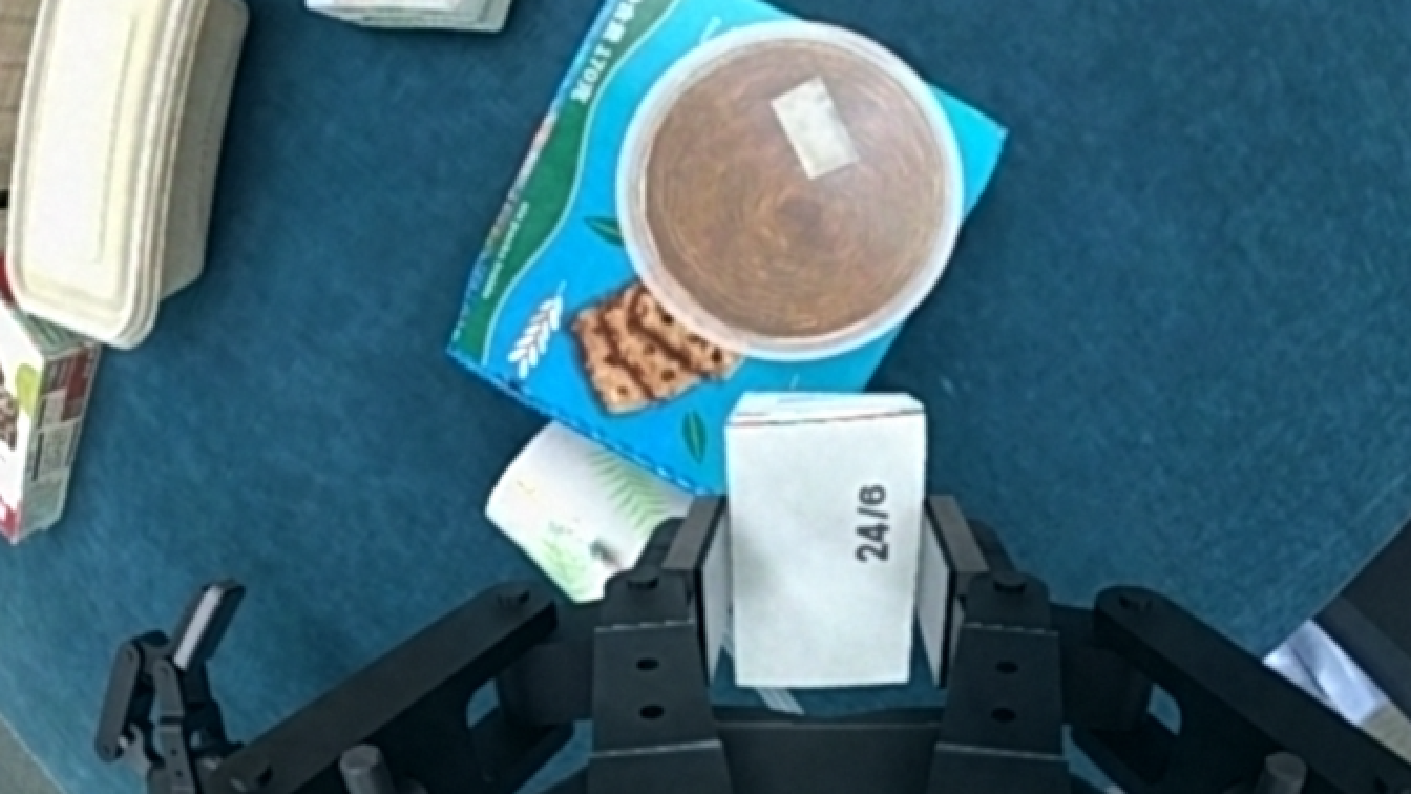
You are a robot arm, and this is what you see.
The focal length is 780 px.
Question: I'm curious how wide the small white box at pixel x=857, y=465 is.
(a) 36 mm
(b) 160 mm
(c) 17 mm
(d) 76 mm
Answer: a

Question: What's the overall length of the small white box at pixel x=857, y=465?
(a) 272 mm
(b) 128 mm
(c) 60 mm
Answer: c

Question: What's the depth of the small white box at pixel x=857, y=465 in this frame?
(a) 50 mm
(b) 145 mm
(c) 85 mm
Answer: b

